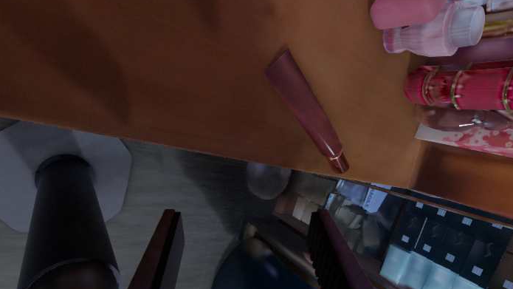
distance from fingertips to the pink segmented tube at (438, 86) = 259 millimeters
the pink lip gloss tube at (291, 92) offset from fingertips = right 37 millimeters; up 38 millimeters; forward 93 millimeters
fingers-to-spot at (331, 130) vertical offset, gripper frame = up 7 millimeters
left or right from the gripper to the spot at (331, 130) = right
